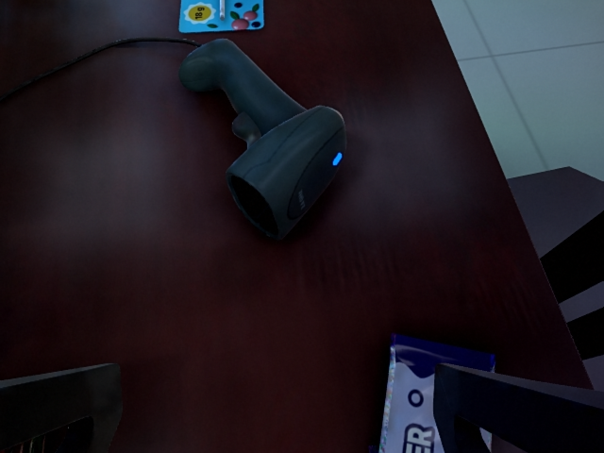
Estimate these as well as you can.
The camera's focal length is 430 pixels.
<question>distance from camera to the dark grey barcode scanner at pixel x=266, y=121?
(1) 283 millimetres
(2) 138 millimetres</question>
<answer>1</answer>
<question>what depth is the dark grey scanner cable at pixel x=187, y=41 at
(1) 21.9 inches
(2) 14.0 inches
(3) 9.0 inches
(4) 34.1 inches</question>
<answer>2</answer>
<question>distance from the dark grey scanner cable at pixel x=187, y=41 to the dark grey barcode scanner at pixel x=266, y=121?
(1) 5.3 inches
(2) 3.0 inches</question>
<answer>1</answer>
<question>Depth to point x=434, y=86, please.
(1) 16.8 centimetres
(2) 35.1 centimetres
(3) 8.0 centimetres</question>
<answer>2</answer>
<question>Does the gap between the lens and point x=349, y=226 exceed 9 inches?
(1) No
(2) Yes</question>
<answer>2</answer>
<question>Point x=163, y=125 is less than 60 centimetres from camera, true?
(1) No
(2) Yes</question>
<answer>2</answer>
